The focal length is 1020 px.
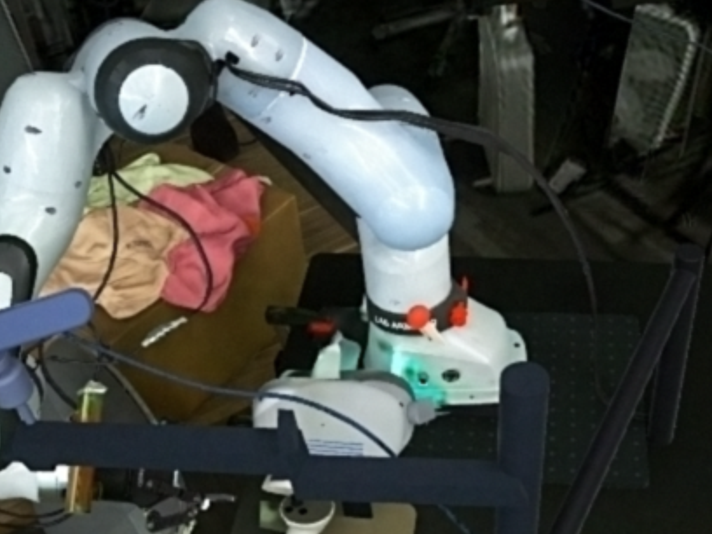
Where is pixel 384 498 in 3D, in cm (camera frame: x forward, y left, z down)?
(79.4, -2.2, 18.0)

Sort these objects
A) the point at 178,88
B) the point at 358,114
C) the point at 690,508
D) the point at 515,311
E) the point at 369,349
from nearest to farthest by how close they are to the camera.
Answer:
1. the point at 178,88
2. the point at 358,114
3. the point at 690,508
4. the point at 369,349
5. the point at 515,311

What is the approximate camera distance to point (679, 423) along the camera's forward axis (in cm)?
137.0

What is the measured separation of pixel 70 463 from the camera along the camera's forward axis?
2.705 ft

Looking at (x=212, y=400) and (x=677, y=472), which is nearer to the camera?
(x=677, y=472)

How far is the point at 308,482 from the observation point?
795 millimetres

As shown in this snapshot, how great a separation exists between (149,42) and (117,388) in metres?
0.576

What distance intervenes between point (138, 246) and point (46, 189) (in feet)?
2.166

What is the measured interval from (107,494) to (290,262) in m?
0.810

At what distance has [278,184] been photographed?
2.325 meters

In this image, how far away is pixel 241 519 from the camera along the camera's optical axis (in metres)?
1.309

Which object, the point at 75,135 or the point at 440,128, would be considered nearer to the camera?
the point at 75,135

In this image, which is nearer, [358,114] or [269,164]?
[358,114]

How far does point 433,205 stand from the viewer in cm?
112.0

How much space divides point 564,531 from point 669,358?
404 mm

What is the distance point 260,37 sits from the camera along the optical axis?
1.062 m

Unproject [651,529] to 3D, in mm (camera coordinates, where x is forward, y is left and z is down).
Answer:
(1249, -356, 317)

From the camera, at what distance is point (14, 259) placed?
101.1 centimetres

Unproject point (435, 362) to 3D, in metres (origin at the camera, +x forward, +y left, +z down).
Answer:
(1.346, -0.104, 0.125)

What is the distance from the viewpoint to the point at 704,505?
50.00 inches

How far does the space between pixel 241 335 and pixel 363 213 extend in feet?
2.530

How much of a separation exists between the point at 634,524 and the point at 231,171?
96.6 centimetres

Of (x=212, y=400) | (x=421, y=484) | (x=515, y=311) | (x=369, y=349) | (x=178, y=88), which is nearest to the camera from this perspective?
(x=421, y=484)
